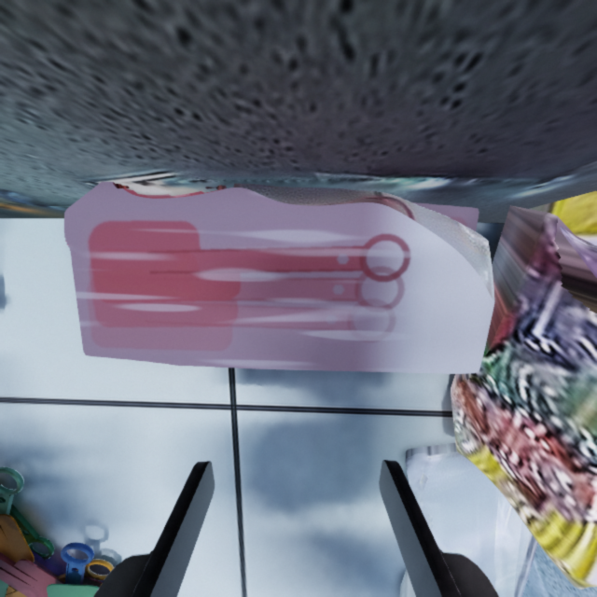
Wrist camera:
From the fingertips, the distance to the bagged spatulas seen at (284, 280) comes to 10.1 cm.
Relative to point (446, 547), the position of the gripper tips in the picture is higher.
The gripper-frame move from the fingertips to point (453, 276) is 10.5 cm right, 9.6 cm up and 3.7 cm forward.
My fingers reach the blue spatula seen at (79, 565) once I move 23.7 cm left, 21.8 cm down and 3.3 cm forward.
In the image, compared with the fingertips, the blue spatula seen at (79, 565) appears lower.
